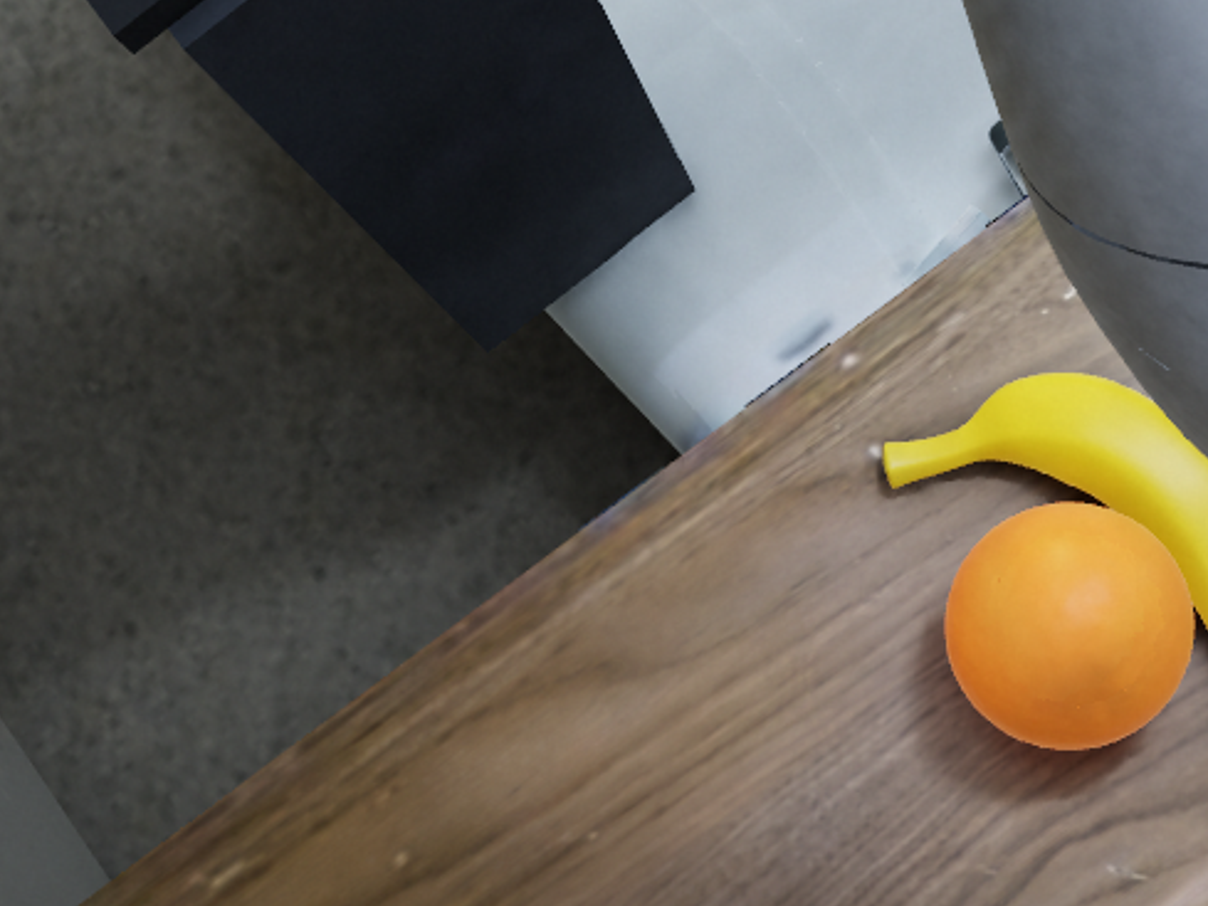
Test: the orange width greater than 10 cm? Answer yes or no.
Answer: No
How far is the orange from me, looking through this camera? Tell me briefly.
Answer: Roughly 82.3 cm from the viewpoint.
